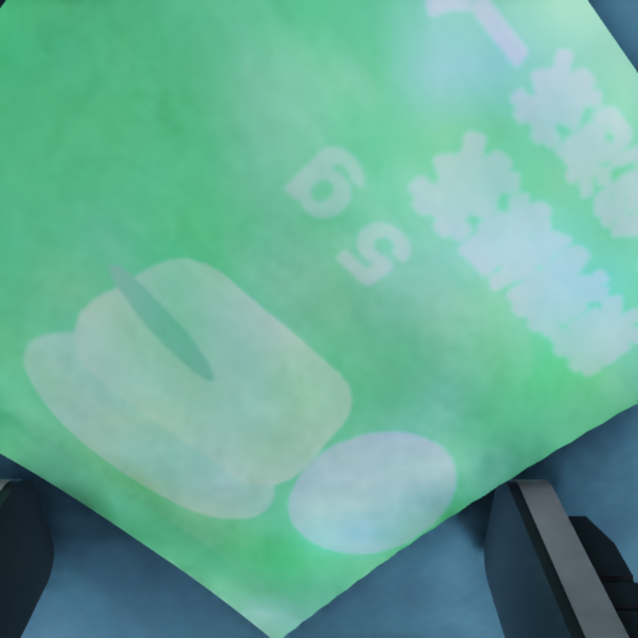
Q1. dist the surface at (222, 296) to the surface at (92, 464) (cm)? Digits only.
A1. 3.7

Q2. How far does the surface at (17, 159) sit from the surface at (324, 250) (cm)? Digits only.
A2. 3.6

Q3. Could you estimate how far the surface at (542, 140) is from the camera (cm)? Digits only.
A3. 6.0

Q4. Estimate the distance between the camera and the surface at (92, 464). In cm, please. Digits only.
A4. 8.4

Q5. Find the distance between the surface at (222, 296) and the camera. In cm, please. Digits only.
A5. 6.8

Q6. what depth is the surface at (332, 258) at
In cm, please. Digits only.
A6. 6.5

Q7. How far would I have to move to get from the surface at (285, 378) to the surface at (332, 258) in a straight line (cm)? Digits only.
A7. 1.8

